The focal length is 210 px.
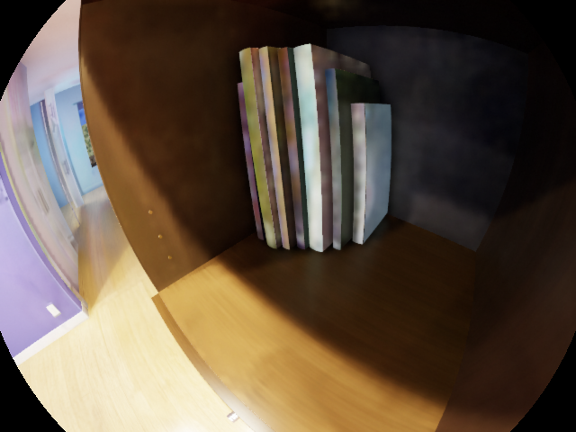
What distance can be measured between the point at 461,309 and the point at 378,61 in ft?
1.206

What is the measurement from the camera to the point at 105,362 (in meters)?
0.846

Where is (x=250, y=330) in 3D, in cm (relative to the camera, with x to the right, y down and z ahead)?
(-3.8, 11.6, 19.2)

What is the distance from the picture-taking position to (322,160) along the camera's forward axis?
0.227 m

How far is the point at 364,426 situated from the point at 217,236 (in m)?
0.271

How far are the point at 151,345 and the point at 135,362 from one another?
7.26 inches

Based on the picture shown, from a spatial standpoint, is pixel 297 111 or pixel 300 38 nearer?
pixel 297 111

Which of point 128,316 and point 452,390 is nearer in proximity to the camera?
point 452,390

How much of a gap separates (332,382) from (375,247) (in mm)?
200

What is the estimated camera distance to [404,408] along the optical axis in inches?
4.35

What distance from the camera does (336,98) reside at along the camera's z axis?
0.642 feet

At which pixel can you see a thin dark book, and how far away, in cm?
(292,94), 19.6 cm

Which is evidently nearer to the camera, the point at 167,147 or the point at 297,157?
the point at 167,147

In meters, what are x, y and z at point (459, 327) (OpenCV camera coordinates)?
(0.196, 0.127, 0.165)

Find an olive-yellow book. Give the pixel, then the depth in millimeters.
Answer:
(269, 191), 252 millimeters

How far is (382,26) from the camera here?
0.697ft

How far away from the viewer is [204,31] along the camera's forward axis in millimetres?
150

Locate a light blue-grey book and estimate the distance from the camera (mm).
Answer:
(373,206), 294 mm

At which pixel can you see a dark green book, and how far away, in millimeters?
(340,89), 195 millimeters

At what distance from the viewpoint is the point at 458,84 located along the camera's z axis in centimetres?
18.7

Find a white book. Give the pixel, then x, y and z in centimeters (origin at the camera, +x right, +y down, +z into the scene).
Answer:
(318, 166), at (3.3, -5.5, 22.7)

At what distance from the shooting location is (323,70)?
18.7 centimetres
